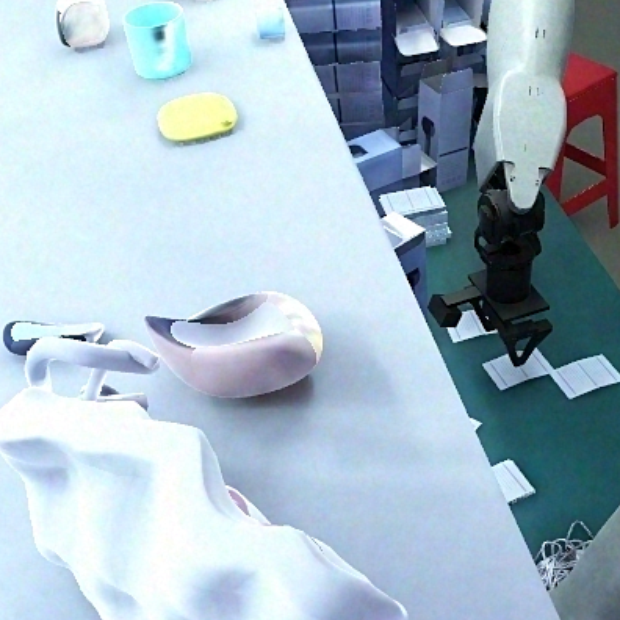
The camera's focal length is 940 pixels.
- Depth-wise, which is further back, the standing grey box near (450, 143) or the white bag near (265, 598)?
- the standing grey box
- distance camera point (298, 27)
I need it in centimeters. Round it.
- 154 centimetres
- Calculate the distance from the standing grey box near (450, 143) to point (500, 291). I need it in centimeters. Round it.
- 49 centimetres
- What's the z-distance of point (500, 291) from the camera? I need it in centimeters. Round it.
- 118 centimetres
- Is point (122, 617) more remote from the camera than point (534, 16)? Reply YES or NO.
- NO
- Is it more than 240 centimetres from the camera to point (315, 50)? Reply YES or NO.
- NO
